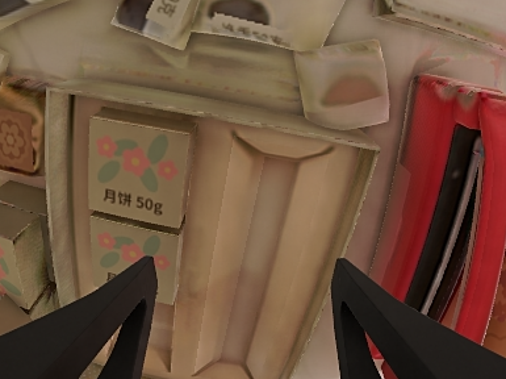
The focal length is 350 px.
Q: What is the depth value of the wrapped pastry located at (345, 80)?
A: 10.8 in.
Q: What is the depth value of the wrapped dark pastry located at (316, 3)?
A: 11.0 in.
Q: What is the depth value of the small floral boxes located at (126, 144)?
A: 10.7 in.
Q: To pick up the wrapped pastry located at (345, 80), how wide is it across?
A: 3.0 in.
